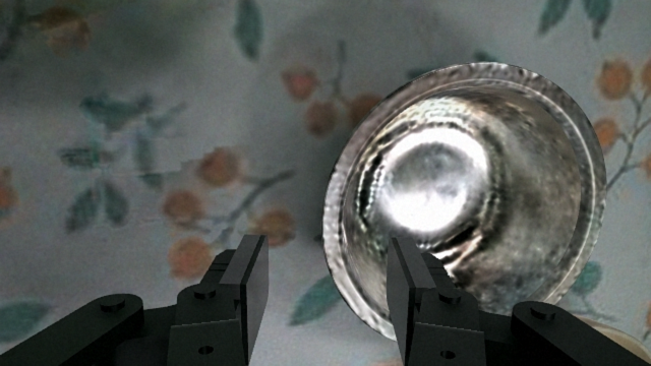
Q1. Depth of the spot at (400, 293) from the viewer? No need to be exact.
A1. Looks like 13 cm.

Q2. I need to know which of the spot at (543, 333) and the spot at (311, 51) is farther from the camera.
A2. The spot at (311, 51) is deeper.

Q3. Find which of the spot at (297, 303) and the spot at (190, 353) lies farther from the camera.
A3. Probably the spot at (297, 303).

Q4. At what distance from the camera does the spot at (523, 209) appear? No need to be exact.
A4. It's about 26 cm away.

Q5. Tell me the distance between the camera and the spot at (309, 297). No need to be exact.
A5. It's 27 cm away.

